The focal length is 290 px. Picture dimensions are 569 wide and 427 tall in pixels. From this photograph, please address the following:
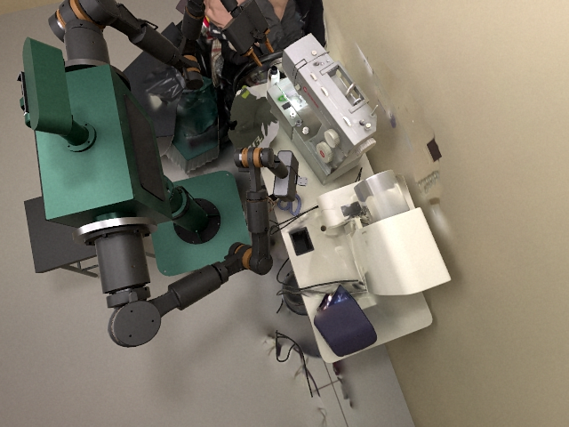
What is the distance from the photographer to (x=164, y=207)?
0.769 m

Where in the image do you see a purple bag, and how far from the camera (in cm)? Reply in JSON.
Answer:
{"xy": [344, 310], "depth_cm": 96.2}

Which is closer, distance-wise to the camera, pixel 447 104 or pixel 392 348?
pixel 447 104

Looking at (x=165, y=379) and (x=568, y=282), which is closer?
(x=568, y=282)

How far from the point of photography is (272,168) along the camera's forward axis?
2.551ft

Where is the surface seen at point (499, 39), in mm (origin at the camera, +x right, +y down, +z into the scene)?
(386, -313, 521)

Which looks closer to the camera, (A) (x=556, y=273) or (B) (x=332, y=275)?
(A) (x=556, y=273)

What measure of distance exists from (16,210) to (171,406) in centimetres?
148.6

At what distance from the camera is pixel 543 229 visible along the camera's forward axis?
549 millimetres

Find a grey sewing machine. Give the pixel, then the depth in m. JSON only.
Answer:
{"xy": [316, 92], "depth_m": 0.850}

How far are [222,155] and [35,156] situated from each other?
1180 millimetres

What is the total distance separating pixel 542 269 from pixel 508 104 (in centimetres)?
33.2

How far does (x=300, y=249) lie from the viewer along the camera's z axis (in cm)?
115.4

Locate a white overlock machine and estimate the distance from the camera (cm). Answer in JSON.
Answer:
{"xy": [375, 220], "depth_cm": 83.3}

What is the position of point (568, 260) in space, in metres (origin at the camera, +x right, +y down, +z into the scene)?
(0.511, 0.084, 0.521)

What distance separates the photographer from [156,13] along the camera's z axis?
2100 mm

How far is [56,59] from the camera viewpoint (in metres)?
0.465

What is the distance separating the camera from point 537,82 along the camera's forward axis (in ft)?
1.581

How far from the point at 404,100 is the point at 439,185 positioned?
10.38 inches

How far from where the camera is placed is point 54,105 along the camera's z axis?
439 millimetres
